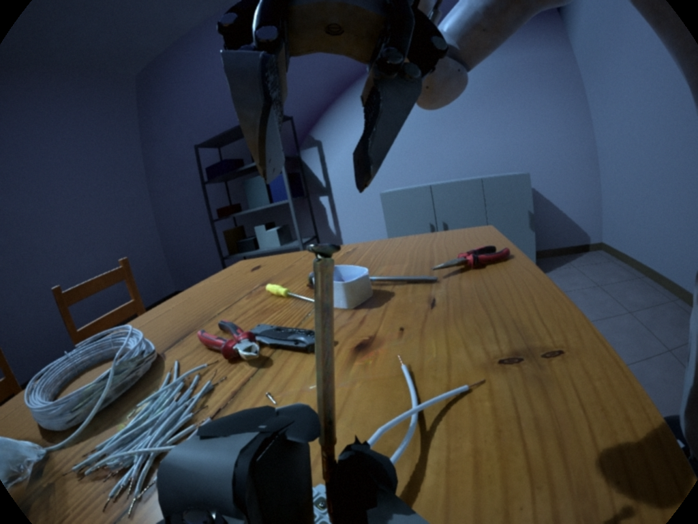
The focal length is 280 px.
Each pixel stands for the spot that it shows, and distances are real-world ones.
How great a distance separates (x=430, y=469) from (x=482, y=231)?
668mm

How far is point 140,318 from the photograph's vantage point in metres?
0.565

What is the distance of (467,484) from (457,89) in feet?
1.572

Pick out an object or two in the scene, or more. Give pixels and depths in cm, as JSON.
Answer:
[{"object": "cut wire", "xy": [122, 455], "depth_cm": 14.7}, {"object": "white cable coil", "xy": [77, 412], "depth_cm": 18.5}, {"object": "screwdriver", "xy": [326, 338], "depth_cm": 7.4}, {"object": "folding knife", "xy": [291, 340], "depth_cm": 33.0}]

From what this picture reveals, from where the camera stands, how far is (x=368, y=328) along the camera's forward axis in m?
0.345

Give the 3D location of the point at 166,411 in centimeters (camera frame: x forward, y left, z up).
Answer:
(21.6, 18.3, -15.0)

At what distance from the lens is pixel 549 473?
0.105 m

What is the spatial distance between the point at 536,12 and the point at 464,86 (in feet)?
0.576

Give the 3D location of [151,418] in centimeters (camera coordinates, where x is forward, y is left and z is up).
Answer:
(20.4, 19.7, -15.6)

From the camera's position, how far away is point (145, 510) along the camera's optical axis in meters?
0.110

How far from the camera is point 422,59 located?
3.82 inches

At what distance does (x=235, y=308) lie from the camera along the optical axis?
512 millimetres

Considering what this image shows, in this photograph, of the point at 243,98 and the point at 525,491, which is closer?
the point at 243,98

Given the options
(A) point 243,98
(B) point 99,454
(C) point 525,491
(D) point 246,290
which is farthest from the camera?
(D) point 246,290

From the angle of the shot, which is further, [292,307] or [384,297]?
[292,307]

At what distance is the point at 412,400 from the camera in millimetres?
204

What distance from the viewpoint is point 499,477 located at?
11.8cm

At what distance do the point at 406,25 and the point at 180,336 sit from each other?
1.683 ft
